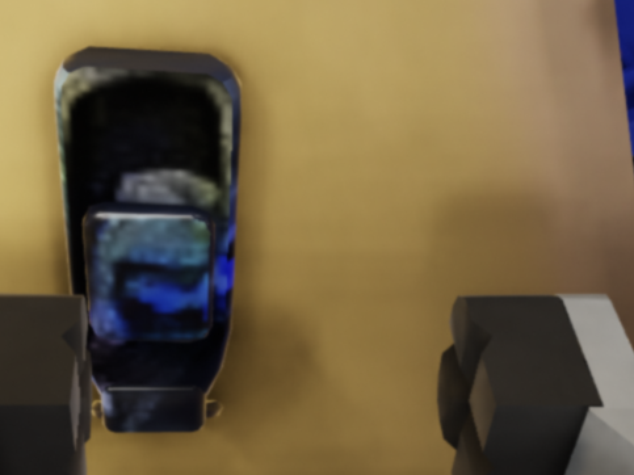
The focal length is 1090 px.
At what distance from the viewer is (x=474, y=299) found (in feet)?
0.362

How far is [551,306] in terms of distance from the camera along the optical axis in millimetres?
110

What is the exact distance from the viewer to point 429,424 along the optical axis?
0.176 meters

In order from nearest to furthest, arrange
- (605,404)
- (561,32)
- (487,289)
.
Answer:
(605,404), (561,32), (487,289)

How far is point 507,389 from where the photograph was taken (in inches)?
3.97

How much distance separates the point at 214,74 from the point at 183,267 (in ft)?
0.092

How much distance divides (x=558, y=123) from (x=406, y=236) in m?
0.025

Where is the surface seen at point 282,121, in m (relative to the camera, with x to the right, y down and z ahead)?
(-0.004, -0.015, 0.138)

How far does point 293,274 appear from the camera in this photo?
0.154 meters

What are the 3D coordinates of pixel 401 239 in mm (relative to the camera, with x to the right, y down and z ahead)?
(11, 0, 151)

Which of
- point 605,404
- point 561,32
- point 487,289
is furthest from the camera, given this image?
point 487,289

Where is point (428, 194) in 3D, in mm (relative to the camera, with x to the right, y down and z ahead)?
(15, -6, 147)

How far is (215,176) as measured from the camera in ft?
0.439

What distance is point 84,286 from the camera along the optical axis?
145 mm

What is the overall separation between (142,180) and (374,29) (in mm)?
33

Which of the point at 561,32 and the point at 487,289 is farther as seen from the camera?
the point at 487,289

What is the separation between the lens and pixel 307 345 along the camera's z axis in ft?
0.535

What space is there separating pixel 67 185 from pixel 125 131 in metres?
0.011

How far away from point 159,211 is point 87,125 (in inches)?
0.57

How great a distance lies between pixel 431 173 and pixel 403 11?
0.024m

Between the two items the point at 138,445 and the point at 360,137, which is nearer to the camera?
the point at 360,137

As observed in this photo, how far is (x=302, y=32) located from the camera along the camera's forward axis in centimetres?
13.0
